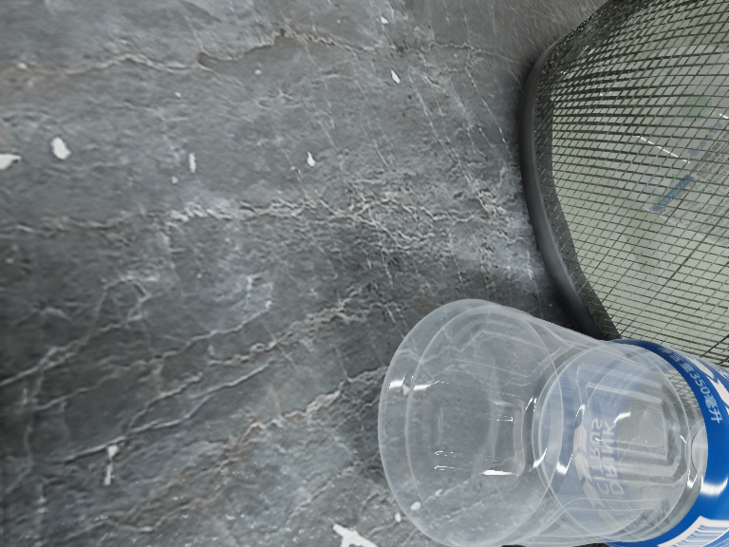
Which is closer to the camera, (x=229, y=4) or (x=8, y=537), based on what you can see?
(x=8, y=537)

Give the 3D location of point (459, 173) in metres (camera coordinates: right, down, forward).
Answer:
(0.037, -0.039, 0.232)

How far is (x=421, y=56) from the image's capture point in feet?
0.782

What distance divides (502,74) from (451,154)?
6.1 centimetres

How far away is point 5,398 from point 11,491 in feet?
0.064

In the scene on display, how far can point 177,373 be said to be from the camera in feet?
0.495

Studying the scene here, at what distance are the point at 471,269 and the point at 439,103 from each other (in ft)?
0.225

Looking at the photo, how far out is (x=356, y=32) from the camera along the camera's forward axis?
22.1 centimetres

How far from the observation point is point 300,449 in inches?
6.46

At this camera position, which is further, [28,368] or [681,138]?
[681,138]

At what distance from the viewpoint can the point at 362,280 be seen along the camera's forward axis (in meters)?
0.191

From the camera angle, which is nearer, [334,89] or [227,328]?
[227,328]

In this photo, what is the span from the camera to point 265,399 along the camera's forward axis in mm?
162

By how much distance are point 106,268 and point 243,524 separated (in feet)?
0.239

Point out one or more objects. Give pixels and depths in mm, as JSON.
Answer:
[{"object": "mesh bin", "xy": [537, 140], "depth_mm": 260}]

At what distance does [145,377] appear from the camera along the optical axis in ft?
0.481

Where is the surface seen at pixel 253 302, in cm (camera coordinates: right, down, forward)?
(-3.1, 0.8, 16.8)

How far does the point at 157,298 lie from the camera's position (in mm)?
153
